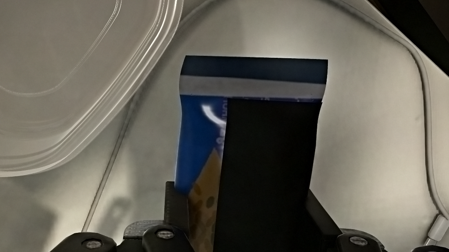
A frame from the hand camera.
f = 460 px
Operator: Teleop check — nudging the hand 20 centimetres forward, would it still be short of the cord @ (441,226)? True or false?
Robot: false
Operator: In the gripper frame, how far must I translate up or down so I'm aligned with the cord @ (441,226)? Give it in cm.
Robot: 6.4 centimetres down relative to the gripper axis.
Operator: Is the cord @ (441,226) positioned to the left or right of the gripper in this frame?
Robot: The answer is right.
